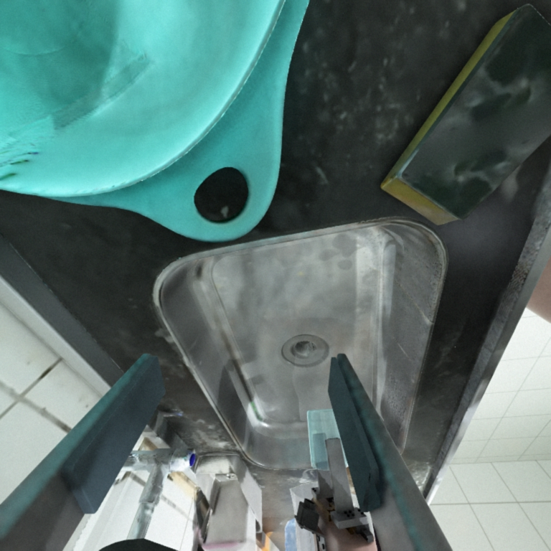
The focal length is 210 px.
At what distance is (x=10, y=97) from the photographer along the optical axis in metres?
0.118

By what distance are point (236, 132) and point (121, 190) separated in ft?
0.201

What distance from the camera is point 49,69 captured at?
0.427 ft

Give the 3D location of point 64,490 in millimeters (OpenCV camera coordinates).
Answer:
(-56, 57, 56)

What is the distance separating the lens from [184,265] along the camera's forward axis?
28.5 cm

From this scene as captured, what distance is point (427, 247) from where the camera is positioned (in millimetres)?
230

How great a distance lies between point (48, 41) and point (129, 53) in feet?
0.146

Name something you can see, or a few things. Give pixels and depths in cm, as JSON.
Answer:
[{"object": "chrome tap", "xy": [161, 462], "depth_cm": 30.6}, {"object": "light grey sink caddy", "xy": [250, 485], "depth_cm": 48.9}, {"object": "faucet fitting", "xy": [181, 463], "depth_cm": 30.5}, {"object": "steel sink", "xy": [186, 335], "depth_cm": 30.3}]

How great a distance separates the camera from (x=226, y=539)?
0.425 metres

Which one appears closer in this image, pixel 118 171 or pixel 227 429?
pixel 118 171

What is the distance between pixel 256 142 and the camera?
91 millimetres

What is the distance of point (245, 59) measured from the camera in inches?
3.70

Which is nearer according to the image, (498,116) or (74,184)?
(74,184)

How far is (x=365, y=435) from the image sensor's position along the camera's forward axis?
0.209 feet

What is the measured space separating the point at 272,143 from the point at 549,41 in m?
0.185

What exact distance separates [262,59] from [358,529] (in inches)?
16.79

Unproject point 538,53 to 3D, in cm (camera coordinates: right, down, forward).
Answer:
(15.8, -13.4, 12.8)

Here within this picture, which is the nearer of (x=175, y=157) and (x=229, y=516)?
(x=175, y=157)
